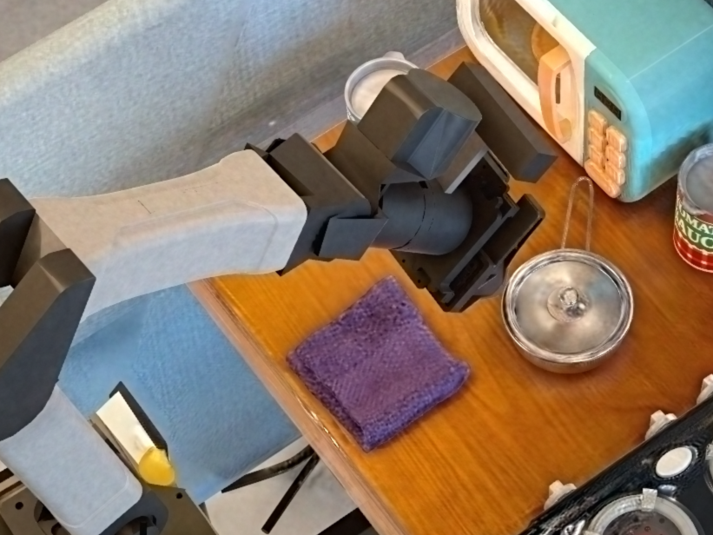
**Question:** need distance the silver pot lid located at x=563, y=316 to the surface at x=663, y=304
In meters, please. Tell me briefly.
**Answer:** It comes to 0.1 meters.

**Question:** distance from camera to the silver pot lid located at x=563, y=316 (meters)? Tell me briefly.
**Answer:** Around 1.7 meters.

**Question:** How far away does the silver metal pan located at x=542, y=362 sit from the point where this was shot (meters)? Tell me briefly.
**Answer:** The depth is 1.7 meters.

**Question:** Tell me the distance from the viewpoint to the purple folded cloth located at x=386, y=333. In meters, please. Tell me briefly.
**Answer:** Approximately 1.7 meters.

